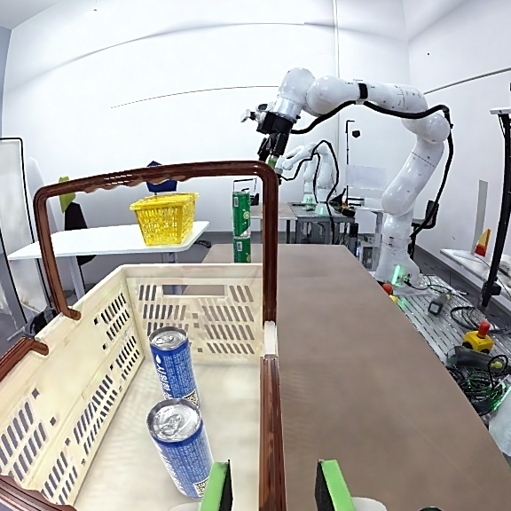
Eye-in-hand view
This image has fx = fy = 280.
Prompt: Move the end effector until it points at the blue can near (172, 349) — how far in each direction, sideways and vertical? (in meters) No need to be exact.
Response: Left 0.12 m / up 0.01 m.

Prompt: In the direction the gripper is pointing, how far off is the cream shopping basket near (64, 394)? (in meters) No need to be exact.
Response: About 0.14 m.

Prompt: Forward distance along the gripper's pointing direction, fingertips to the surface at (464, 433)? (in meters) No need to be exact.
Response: About 0.21 m.

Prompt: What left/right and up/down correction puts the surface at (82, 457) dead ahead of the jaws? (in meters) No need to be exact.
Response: Left 0.23 m / down 0.13 m.

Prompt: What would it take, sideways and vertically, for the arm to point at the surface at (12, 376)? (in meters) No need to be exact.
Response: Left 0.23 m / up 0.00 m.

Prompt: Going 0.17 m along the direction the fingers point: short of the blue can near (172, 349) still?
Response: Yes.

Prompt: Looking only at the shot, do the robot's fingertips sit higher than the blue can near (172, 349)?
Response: No.

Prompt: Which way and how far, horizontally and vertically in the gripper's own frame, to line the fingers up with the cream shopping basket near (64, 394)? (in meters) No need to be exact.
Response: Left 0.23 m / down 0.04 m.

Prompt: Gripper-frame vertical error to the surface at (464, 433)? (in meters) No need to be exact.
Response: Down 0.14 m.

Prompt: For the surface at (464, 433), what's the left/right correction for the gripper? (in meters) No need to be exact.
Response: Right 0.31 m.

